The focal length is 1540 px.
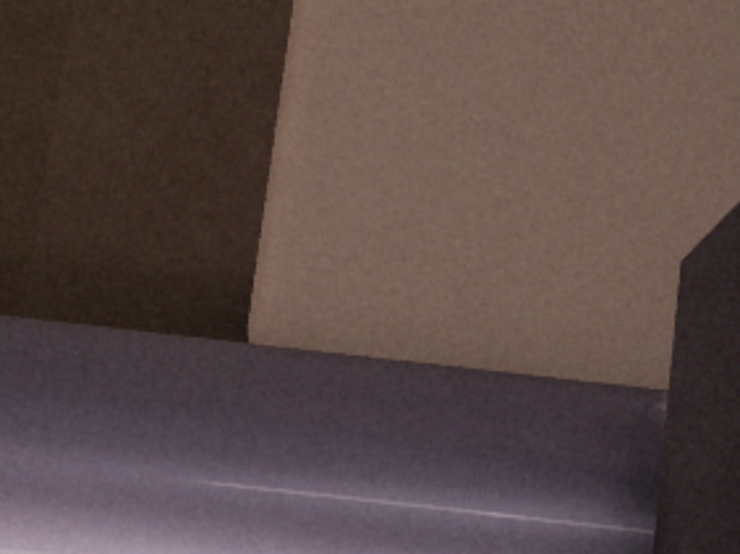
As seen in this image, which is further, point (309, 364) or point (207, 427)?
point (309, 364)

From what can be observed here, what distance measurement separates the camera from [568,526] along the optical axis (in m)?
0.319

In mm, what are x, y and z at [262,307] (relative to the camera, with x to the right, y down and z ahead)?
(-27, 8, 393)

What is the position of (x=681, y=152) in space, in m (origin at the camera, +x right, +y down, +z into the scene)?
(0.082, -0.033, 0.405)

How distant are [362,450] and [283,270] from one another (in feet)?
0.264

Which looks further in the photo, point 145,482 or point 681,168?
point 681,168

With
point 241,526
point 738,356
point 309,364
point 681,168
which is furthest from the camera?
point 681,168

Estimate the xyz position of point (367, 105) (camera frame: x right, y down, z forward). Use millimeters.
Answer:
(-1, -45, 405)

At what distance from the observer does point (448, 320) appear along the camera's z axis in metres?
0.393

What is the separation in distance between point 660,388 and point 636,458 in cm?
6.0

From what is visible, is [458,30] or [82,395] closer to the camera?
[82,395]

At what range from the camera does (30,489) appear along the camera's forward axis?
317 mm

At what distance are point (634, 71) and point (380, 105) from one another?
0.069 m

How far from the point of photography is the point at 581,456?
33.2 cm

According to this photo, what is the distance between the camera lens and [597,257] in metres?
0.398

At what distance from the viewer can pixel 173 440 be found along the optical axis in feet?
1.067

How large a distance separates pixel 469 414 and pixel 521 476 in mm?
24

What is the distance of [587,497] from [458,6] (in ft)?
0.492

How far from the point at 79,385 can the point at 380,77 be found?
0.403 ft

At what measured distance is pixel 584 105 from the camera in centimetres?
40.7

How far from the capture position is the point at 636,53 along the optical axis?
0.410 m

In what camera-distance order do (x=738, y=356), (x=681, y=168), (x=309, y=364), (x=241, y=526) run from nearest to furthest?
1. (x=738, y=356)
2. (x=241, y=526)
3. (x=309, y=364)
4. (x=681, y=168)

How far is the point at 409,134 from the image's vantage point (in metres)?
0.404
